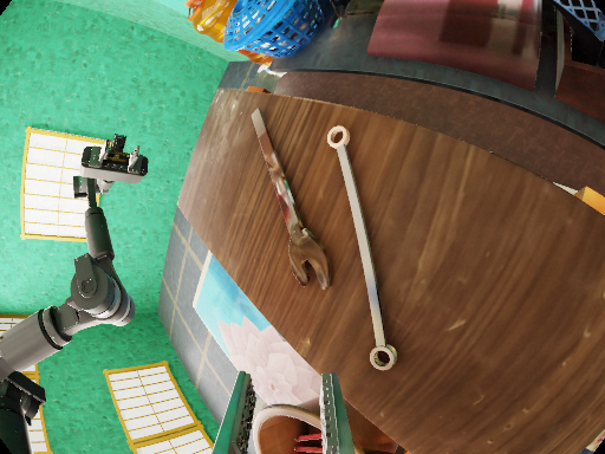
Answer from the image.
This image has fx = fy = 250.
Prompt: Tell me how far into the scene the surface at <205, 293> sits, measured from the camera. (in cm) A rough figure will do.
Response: ~58 cm.

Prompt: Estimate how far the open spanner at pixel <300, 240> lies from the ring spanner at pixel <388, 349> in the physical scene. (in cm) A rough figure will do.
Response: ~11 cm.

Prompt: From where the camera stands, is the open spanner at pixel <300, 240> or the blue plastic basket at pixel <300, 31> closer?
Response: The open spanner.

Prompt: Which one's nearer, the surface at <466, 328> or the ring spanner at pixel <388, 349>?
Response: The surface at <466, 328>.

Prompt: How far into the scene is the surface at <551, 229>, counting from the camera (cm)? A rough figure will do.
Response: ~10 cm.

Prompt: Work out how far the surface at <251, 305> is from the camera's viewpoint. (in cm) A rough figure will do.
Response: ~46 cm.

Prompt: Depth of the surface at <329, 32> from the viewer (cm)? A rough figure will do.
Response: ~39 cm.

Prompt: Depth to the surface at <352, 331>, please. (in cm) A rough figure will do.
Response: ~18 cm.

